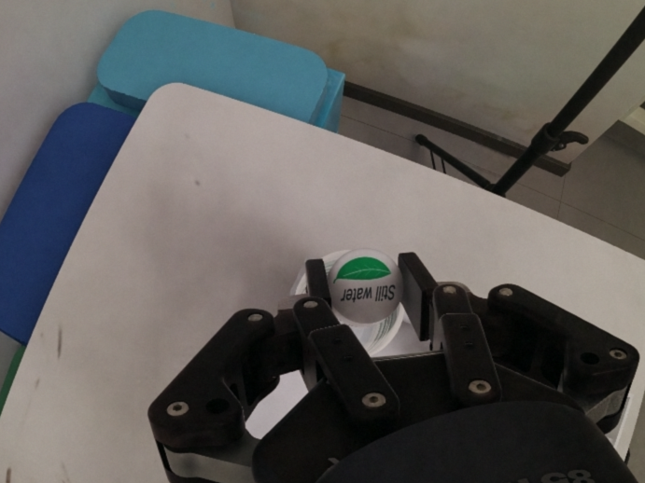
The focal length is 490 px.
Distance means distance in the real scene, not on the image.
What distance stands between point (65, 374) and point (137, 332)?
0.085 metres

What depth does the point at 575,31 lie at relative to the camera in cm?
66.5

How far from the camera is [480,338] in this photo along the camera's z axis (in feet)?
0.426

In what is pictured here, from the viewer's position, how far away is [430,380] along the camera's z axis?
125 mm

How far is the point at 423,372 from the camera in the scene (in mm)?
128

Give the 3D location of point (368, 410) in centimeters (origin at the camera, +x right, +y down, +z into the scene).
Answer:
(1.1, 3.8, 10.6)

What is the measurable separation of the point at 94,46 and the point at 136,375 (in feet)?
1.380

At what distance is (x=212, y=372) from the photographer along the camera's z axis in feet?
0.419

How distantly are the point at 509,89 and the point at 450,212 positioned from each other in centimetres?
53.8

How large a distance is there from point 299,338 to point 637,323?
443 millimetres

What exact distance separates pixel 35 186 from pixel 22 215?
0.125 feet

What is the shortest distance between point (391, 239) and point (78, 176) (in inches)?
13.68

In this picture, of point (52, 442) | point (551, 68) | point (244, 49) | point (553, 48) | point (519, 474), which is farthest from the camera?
point (551, 68)

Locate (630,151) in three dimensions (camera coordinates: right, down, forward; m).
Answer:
(0.797, -0.225, 1.091)

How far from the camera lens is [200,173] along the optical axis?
1.523 feet

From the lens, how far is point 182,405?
4.52 inches

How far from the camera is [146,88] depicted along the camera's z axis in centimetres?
53.4

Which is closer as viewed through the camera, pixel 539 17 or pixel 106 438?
pixel 106 438

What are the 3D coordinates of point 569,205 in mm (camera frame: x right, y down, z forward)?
(572, -80, 1044)

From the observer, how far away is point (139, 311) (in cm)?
42.8

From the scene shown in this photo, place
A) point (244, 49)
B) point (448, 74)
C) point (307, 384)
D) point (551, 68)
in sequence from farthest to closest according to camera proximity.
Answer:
point (448, 74) > point (551, 68) > point (244, 49) > point (307, 384)

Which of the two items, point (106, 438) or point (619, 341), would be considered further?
point (106, 438)
